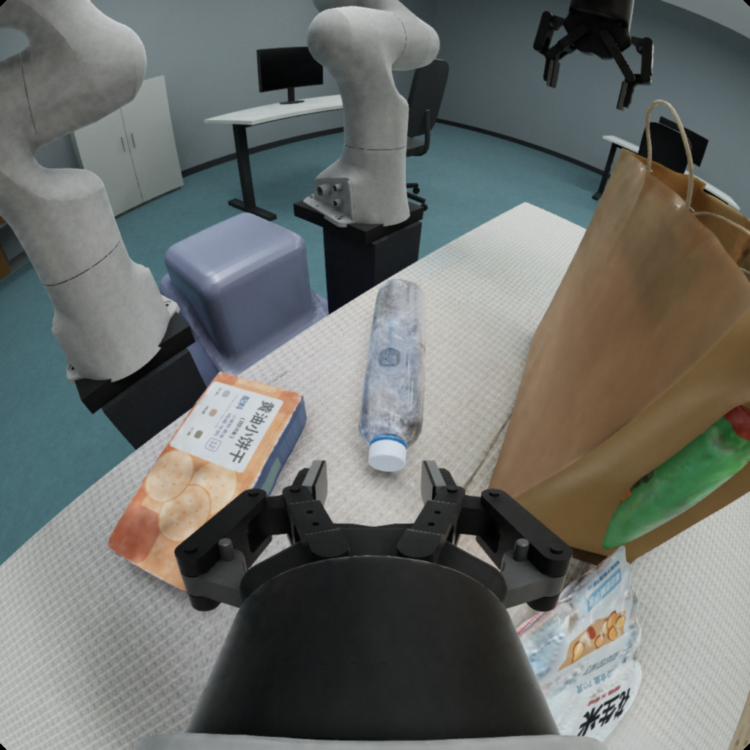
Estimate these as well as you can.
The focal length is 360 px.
**Tell me how to nudge the arm so it's aiming right at the clear water bottle @ (x=398, y=387). Report lengths in cm. Leave out the unit. Positive means right and down.**
2.2, -3.0

**How far must the arm move sideways so the gripper is aligned with the surface at (x=646, y=217), in cm? Leave out the unit. Count right as positive.**
19.3

**If I wanted my jaws lined up with the surface at (x=617, y=498), how far would I slide sideways, in cm? Leave out the unit. Use signs: + is right.**
19.0

**Is the surface at (x=488, y=400) sitting left or right of the fingertips?**
right

**Does the TCP fall short of the clear water bottle @ (x=398, y=387) after 7cm along its heading? (Y/N)**
Y

**With 5cm more along my pointing direction, would I still be short of the surface at (x=617, y=498)? (Y/N)**
N

**I need the approach-axis distance from the fingertips to the surface at (x=488, y=400). Report lengths in cm. Leave out the unit.**
19.3

